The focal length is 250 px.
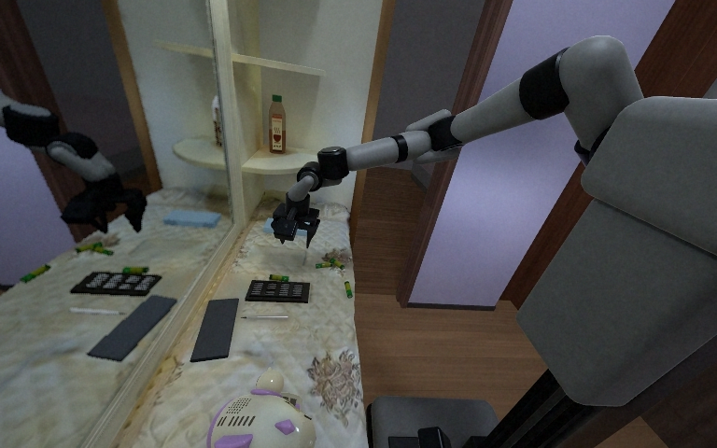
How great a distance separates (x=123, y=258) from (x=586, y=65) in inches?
27.02

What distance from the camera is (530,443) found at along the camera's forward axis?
1.853 ft

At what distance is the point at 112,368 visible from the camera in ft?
1.145

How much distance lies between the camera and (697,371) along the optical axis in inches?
15.64

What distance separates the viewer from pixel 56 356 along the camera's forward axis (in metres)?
0.270

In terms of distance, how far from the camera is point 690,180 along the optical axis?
0.253 meters

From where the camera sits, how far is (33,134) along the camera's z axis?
0.758ft

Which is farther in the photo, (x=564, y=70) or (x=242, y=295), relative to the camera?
(x=242, y=295)

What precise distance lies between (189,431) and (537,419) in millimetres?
687

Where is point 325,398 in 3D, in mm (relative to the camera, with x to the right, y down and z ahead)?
(-58, 306, 442)

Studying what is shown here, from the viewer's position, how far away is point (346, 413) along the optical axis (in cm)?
42.7

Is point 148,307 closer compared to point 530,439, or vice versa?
point 148,307

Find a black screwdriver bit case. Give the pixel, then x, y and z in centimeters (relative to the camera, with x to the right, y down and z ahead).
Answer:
[278,299], at (-19.2, 18.1, 60.4)

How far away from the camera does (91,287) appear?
1.003ft

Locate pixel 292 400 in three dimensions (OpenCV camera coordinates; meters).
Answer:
(-0.108, 0.289, 0.411)

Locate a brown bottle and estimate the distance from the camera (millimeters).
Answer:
(278, 142), 882 millimeters

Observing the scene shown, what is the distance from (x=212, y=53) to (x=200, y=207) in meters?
0.339

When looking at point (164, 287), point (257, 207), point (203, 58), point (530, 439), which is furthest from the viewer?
point (257, 207)

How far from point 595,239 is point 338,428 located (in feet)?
1.605
